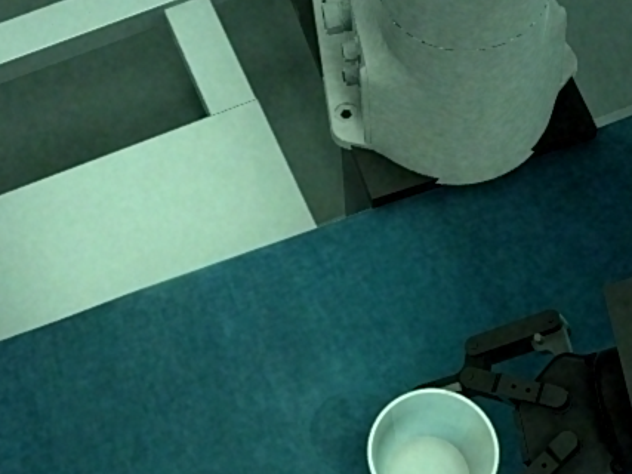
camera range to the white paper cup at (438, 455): 83 cm
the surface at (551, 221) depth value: 94 cm
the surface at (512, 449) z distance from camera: 87 cm
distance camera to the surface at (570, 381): 75 cm
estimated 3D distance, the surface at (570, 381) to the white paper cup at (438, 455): 11 cm
